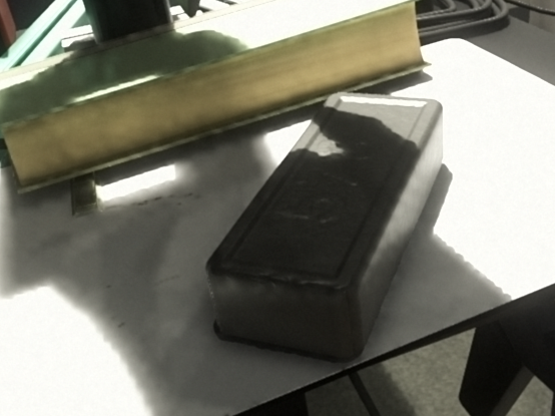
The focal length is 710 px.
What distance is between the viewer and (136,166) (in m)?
0.334

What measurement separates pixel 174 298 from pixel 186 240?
0.034 meters

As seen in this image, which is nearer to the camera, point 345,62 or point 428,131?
point 428,131

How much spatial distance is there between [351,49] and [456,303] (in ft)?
0.563

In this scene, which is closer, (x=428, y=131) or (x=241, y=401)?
(x=241, y=401)

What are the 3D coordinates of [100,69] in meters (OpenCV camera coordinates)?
(-0.090, -0.070, 0.365)

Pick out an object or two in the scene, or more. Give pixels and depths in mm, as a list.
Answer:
- grey rectangular block (309,256): 216 mm
- light green hardcover book (184,83): 333 mm
- dark cable coil (428,30): 577 mm

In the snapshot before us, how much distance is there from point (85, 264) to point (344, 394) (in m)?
1.337

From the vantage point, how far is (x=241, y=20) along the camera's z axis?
1.329ft

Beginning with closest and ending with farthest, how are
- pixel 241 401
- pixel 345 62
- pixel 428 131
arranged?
pixel 241 401 → pixel 428 131 → pixel 345 62

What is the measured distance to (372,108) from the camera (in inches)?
11.47

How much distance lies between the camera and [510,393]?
1.318 feet

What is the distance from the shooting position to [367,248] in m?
0.214

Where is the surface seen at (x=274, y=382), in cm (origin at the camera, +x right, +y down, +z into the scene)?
(-0.1, 5.3, 21.2)

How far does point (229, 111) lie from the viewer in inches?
13.50

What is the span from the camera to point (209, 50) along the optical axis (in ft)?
1.148

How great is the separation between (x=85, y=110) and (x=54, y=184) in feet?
0.125

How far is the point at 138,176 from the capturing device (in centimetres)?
32.6
